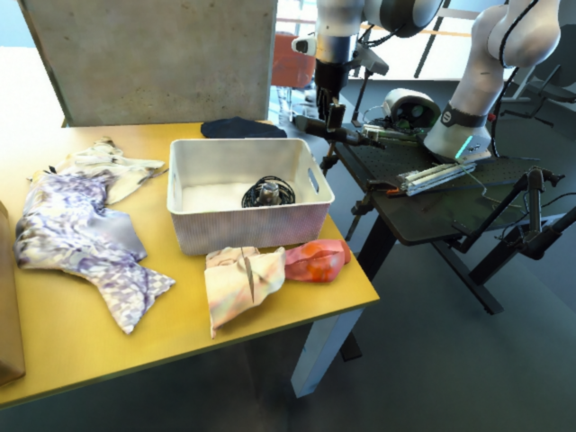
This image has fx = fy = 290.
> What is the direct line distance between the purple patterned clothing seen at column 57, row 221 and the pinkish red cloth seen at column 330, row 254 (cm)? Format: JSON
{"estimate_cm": 64.3}
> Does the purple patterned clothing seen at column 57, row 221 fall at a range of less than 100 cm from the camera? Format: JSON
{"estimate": true}
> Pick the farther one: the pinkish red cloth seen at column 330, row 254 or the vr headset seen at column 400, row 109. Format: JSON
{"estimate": "vr headset"}
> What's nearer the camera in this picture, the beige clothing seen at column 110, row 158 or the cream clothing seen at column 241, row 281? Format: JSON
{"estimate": "cream clothing"}
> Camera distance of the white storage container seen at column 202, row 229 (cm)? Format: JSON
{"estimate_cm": 65.8}
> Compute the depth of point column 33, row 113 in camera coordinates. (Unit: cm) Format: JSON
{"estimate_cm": 108.1}
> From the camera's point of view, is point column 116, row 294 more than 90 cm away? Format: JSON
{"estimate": false}
